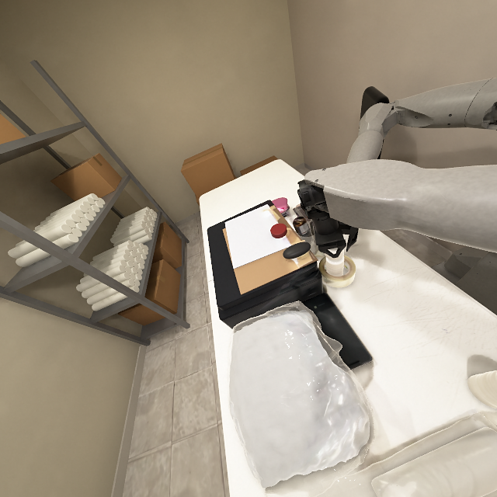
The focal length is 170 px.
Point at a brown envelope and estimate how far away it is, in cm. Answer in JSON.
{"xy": [245, 274], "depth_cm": 55.8}
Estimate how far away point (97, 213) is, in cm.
116.2
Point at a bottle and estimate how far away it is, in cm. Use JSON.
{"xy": [300, 227], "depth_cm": 60.8}
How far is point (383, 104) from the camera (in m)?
0.681
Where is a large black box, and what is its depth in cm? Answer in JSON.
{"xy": [286, 287], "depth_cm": 52.6}
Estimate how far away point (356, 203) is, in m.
0.289
